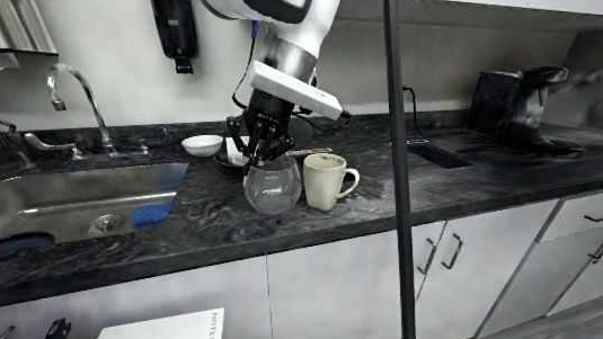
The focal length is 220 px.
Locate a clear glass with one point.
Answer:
[280, 174]

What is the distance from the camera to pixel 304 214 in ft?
1.612

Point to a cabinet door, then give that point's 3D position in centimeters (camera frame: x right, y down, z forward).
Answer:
(538, 282), at (90.9, 43.8, 86.5)

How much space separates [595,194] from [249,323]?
42.45 inches

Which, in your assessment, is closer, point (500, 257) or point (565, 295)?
point (500, 257)

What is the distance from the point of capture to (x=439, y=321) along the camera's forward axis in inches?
31.34

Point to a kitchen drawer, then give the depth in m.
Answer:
(602, 210), 0.752 m

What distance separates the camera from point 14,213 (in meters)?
0.656

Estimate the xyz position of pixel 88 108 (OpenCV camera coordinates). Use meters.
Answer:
(-0.739, -0.208, 0.751)

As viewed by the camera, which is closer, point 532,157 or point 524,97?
point 532,157

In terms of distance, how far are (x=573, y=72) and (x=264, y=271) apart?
6.164ft

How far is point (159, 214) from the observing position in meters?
0.673

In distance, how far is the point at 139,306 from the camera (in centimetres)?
40.4

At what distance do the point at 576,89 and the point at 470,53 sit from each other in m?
0.698

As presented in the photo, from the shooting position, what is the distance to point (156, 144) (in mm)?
845

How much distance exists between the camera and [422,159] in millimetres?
811

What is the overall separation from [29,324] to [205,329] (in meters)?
0.298

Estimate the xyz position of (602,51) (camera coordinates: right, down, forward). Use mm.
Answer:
(1474, -578, 1157)

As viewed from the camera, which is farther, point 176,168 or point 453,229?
point 176,168

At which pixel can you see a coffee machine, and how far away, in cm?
[506,119], 96.9 cm

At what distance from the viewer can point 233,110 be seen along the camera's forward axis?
890 millimetres

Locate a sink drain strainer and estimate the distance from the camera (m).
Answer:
(99, 230), 0.672 m
